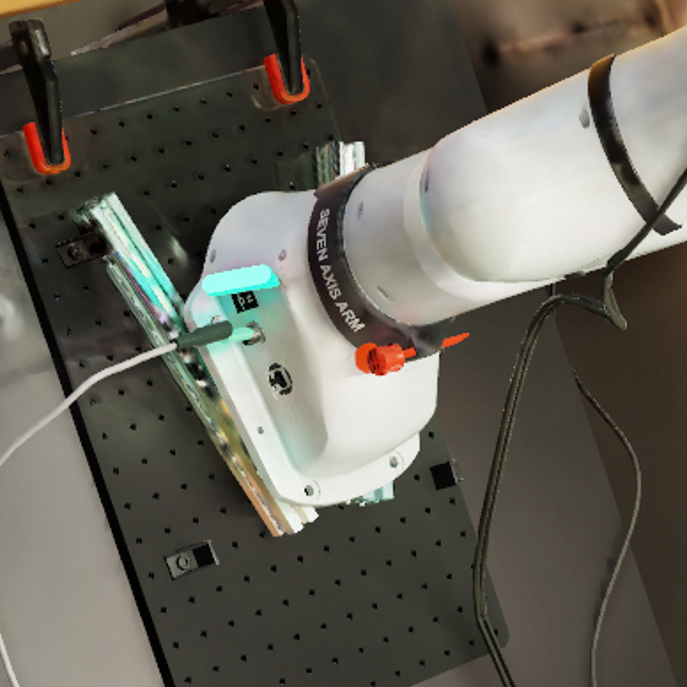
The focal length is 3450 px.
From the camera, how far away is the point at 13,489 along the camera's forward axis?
7.665 ft

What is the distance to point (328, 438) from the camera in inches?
92.87

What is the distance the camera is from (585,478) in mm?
2653

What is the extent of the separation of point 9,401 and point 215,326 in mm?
152

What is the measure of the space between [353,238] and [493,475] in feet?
0.696

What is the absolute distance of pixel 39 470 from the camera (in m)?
2.352

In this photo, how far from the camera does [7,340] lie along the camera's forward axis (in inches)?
92.82

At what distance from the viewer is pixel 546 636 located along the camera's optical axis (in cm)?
259.8

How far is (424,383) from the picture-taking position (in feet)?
7.827

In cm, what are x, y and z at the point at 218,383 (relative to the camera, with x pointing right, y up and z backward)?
(-8.6, -2.8, -238.1)

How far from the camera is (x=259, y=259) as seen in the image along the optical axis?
235.1cm

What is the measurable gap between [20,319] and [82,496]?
129mm

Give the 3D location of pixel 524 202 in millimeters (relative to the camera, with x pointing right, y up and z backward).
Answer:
(109, 85, -2076)

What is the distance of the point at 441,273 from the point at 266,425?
215 mm

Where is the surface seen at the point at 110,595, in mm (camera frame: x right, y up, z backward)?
(-160, -174, -2367)

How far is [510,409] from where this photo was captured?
2330mm

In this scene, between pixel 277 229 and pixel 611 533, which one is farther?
pixel 611 533

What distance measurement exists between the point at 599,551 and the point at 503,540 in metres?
0.095

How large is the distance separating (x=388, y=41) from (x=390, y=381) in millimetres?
366
